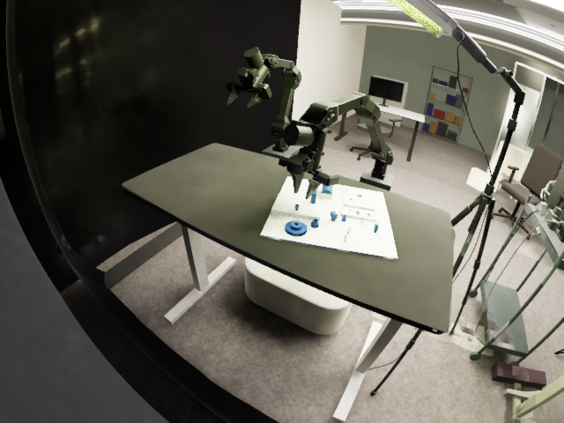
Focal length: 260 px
Between the point at 166,238 and the light stand located at 432,22, what's the distance?
~2097 mm
Would you say the point at 456,267 lies more than 400 mm from where the camera is? (Y/N)
Y
Please report the distance between the lens and the cart located at 505,332.
~1064 mm
Need depth of the light stand located at 432,22 from the camera.
~553 mm
Range to the point at 395,264?
~642 mm
How much extra depth does the point at 300,373 have over the point at 345,223?
~377 mm
Distance of the point at 401,330 from the lens?
~1375 mm
